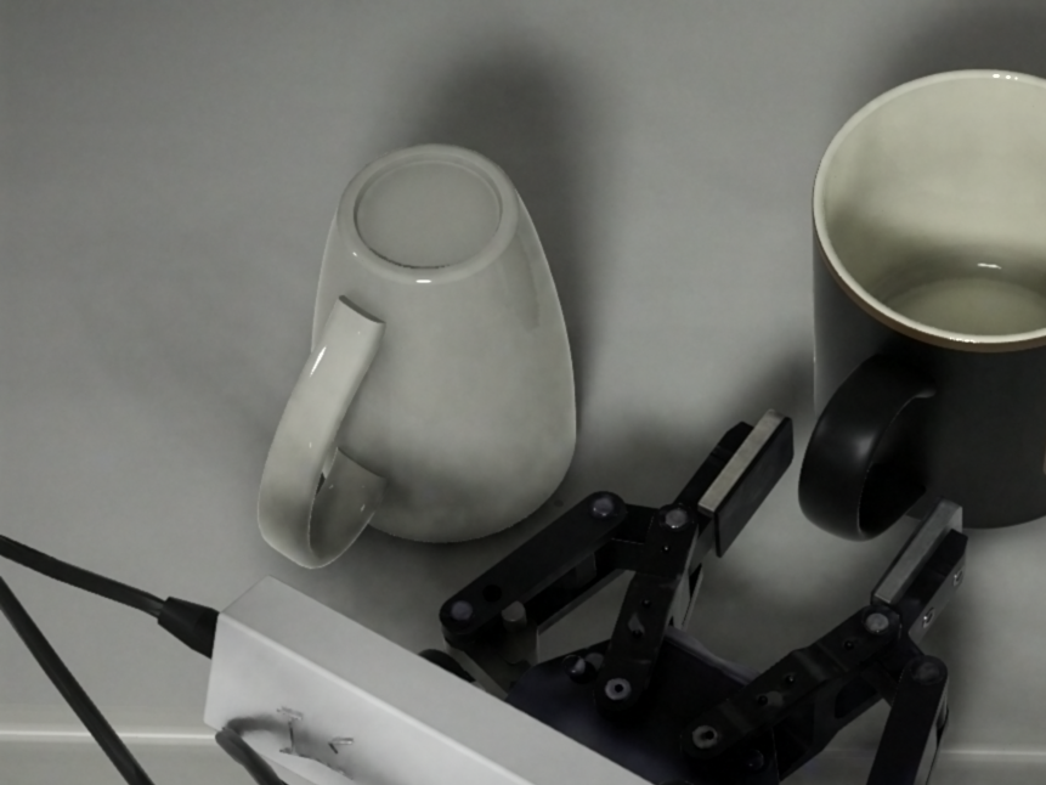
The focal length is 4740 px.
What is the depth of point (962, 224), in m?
1.307
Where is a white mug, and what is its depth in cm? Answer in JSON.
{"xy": [430, 317], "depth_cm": 121.1}
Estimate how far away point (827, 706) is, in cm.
118.9
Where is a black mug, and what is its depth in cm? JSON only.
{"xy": [944, 379], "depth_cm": 122.6}
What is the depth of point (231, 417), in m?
1.306
